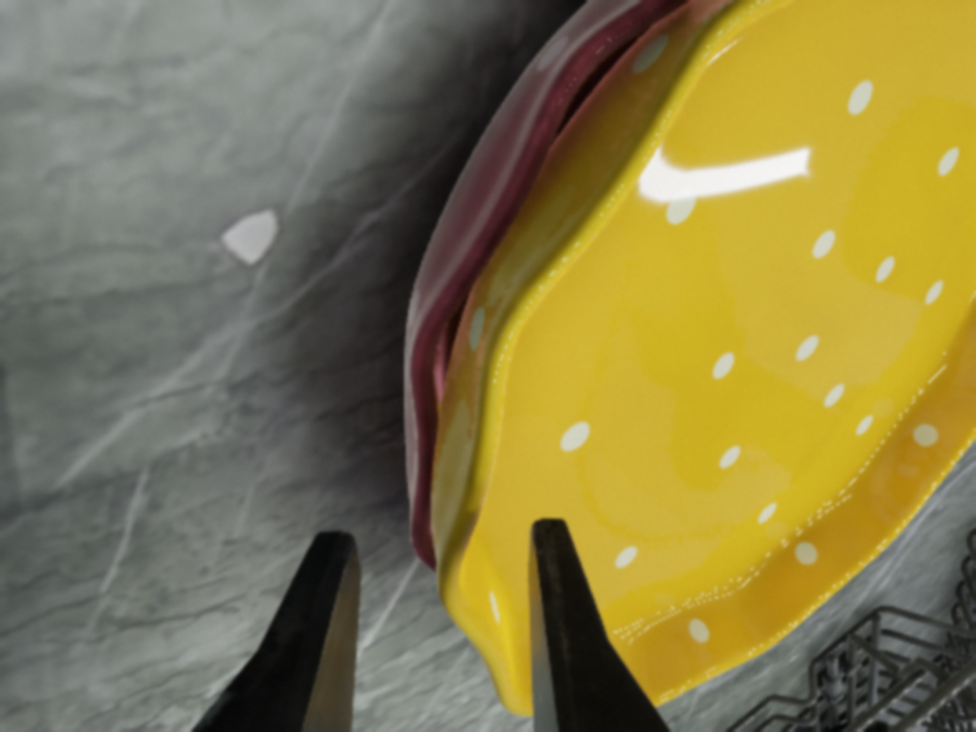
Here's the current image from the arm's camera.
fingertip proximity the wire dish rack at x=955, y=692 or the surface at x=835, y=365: the surface at x=835, y=365
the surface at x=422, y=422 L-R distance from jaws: 5 mm to the left
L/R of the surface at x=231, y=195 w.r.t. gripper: left
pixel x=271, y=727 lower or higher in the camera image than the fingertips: lower
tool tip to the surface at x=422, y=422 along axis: 21 mm
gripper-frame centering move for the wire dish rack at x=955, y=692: 186 mm to the right, then 176 mm down
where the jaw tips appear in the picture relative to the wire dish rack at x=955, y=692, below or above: above
